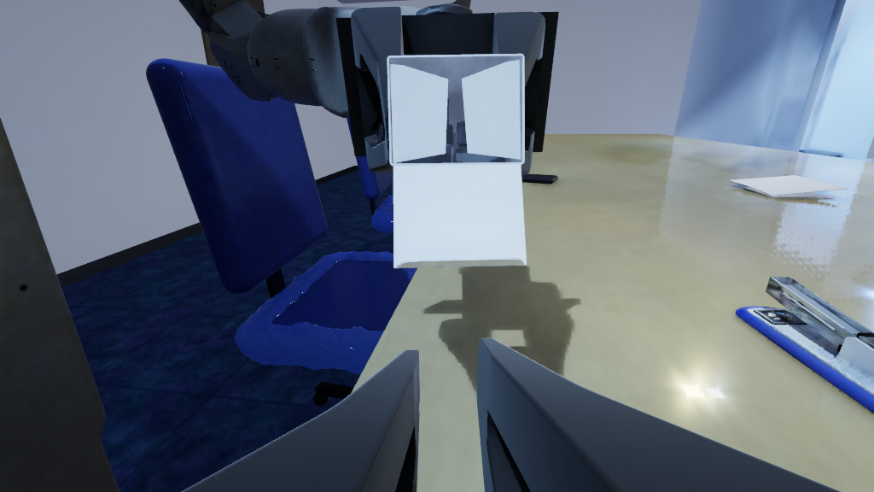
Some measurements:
Give your best guess for how wide the white box located at (483, 217) is. Measure in m. A rough figure will do. Just the number.
Answer: 0.03
Work out which of the folded white paper located at (801, 190) and the white box located at (483, 217) is closer to the camera.
Answer: white box
